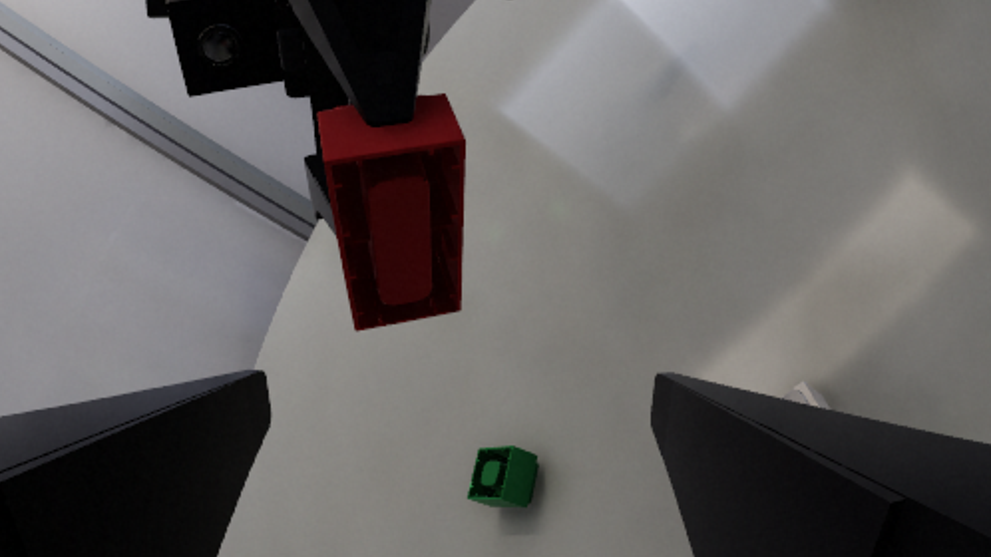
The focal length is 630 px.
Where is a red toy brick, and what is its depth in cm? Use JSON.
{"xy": [414, 237], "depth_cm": 15.5}
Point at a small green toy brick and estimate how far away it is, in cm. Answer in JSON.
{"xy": [508, 474], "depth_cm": 32.0}
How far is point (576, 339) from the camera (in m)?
0.375
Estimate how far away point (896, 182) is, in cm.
24.5
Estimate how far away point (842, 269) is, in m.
0.249
